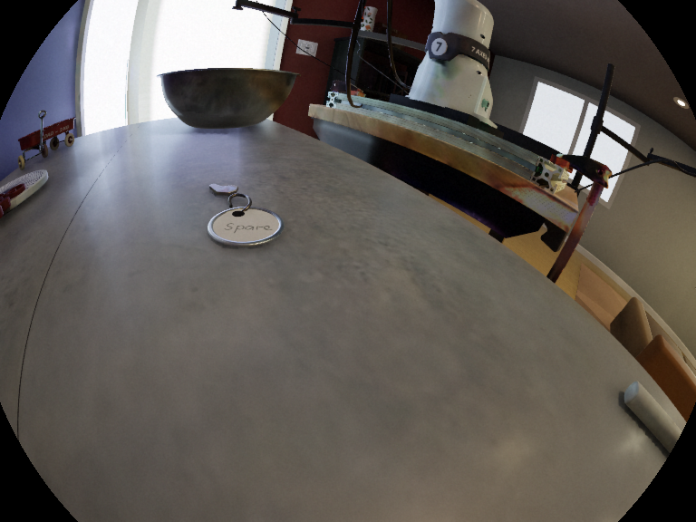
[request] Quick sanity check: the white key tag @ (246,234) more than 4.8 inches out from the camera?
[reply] No
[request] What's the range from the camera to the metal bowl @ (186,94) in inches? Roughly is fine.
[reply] Approximately 8 inches
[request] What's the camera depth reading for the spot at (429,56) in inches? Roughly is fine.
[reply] Approximately 13 inches
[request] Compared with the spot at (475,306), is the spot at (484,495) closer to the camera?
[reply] Yes
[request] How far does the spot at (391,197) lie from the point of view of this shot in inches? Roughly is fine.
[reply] Approximately 6 inches
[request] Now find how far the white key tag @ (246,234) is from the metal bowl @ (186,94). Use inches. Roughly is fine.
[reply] Approximately 9 inches
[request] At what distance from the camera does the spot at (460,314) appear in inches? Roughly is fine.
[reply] Approximately 3 inches
